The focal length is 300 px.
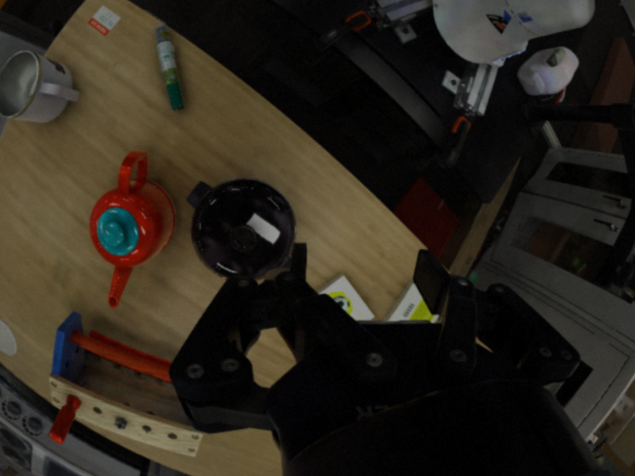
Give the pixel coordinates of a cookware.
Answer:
[225,241]

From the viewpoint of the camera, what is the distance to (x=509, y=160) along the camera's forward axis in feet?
1.77

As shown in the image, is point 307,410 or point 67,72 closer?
point 307,410

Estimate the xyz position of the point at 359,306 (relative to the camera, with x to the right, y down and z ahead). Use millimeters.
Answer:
(68, 109, 462)

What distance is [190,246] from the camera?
392 mm

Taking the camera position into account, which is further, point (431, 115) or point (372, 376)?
point (431, 115)

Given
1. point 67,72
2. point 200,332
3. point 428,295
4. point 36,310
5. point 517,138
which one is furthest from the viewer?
point 517,138

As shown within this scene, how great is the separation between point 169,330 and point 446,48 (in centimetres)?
68.5

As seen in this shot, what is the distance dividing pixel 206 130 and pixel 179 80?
0.277 ft

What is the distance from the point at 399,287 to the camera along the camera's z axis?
1.594ft

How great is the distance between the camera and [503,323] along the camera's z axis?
0.397ft

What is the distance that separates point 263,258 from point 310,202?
0.375 ft

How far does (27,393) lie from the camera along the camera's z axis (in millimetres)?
446

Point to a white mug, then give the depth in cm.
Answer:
(45, 87), 21.6 cm

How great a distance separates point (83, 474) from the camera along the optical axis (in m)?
0.40

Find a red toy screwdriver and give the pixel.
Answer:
(56,428)

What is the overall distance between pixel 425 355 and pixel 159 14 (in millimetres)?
1436

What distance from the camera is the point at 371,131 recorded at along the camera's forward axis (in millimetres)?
1199

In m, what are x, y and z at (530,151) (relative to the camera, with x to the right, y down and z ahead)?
(1.258, -0.533, 1.400)

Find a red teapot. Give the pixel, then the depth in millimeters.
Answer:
(155, 217), 304 millimeters

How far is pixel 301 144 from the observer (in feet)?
1.28
